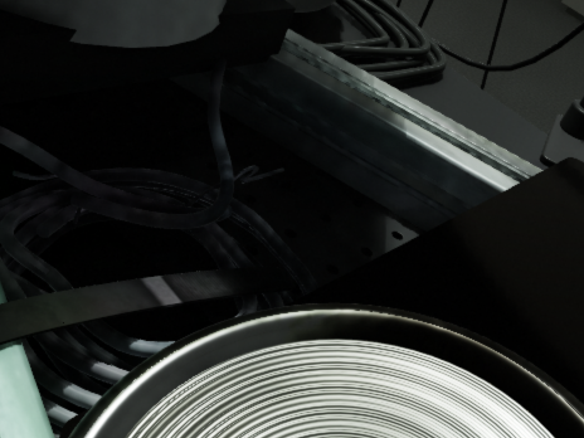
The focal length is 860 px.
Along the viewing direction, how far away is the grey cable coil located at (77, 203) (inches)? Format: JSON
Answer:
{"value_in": 11.6}
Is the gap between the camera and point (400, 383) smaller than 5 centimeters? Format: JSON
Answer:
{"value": false}
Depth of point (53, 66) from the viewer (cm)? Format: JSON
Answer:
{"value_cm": 31.6}
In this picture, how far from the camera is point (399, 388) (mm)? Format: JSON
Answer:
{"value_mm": 89}
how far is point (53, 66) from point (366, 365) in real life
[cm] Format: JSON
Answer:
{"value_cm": 25.5}
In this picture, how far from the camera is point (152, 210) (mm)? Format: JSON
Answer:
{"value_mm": 298}
